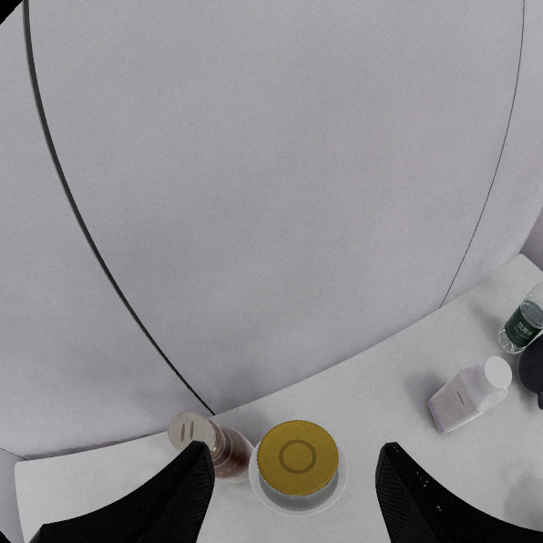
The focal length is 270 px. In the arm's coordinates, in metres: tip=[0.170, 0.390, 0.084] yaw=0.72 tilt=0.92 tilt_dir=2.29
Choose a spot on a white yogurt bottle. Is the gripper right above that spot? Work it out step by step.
White yogurt bottle: at (464, 394)
Spot straight below the gripper: (296, 477)
Offset right in the image ~ 0.182 m
Offset up in the image ~ 0.068 m
Image right, in the arm's axes = (cos(yaw), sin(yaw)) = (cos(0.72), sin(0.72)) = (0.752, 0.659)
Image up, in the arm's axes = (-sin(yaw), cos(yaw)) = (-0.659, 0.752)
Move = offset right * image right + offset up * image up = 0.182 * (0.752, 0.659) + 0.068 * (-0.659, 0.752) = (0.092, 0.171) m
Target = tip + move = (0.170, 0.390) + (0.092, 0.171) = (0.262, 0.561) m
Distance to move = sqrt(0.092**2 + 0.171**2) = 0.194 m
Lined up (within 0.02 m)? 0.194 >= 0.02, so no
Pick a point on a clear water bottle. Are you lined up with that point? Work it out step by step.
Clear water bottle: at (523, 333)
Spot straight below the gripper: (296, 477)
Offset right in the image ~ 0.356 m
Offset up in the image ~ 0.152 m
Image right, in the arm's axes = (cos(yaw), sin(yaw)) = (cos(0.72), sin(0.72)) = (0.752, 0.659)
Image up, in the arm's axes = (-sin(yaw), cos(yaw)) = (-0.659, 0.752)
Move = offset right * image right + offset up * image up = 0.356 * (0.752, 0.659) + 0.152 * (-0.659, 0.752) = (0.168, 0.349) m
Target = tip + move = (0.170, 0.390) + (0.168, 0.349) = (0.338, 0.739) m
Distance to move = sqrt(0.168**2 + 0.349**2) = 0.387 m
Lined up (within 0.02 m)? 0.387 >= 0.02, so no
